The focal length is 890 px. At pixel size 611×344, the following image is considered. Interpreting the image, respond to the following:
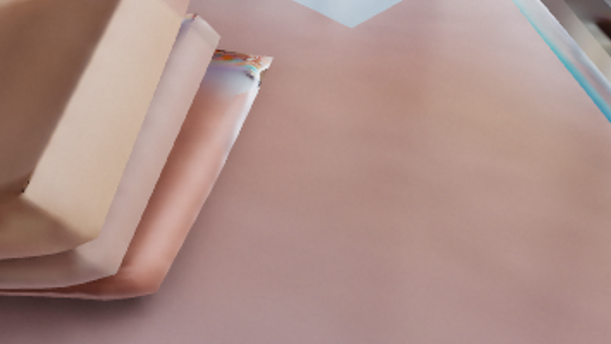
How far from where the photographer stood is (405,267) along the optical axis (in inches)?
9.06

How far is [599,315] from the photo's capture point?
0.722ft

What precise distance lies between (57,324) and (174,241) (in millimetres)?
32

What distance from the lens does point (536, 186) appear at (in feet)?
0.842

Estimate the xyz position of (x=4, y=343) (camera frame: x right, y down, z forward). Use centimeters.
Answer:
(-6.4, 3.7, 20.9)

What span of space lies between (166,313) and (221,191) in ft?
0.142

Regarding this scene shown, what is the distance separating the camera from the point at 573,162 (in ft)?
0.873

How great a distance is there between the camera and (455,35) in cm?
31.9

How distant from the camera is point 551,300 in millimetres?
224

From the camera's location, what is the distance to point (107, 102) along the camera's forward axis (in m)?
0.218

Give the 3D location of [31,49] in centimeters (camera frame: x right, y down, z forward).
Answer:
(-7.0, -3.2, 24.4)

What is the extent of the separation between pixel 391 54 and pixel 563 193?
0.083 meters

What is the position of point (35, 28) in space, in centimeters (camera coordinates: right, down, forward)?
(-7.2, -3.9, 25.4)

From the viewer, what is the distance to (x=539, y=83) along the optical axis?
0.298 metres

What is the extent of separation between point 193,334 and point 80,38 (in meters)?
0.082

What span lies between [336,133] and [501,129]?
0.053 metres

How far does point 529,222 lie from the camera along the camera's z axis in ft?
0.803
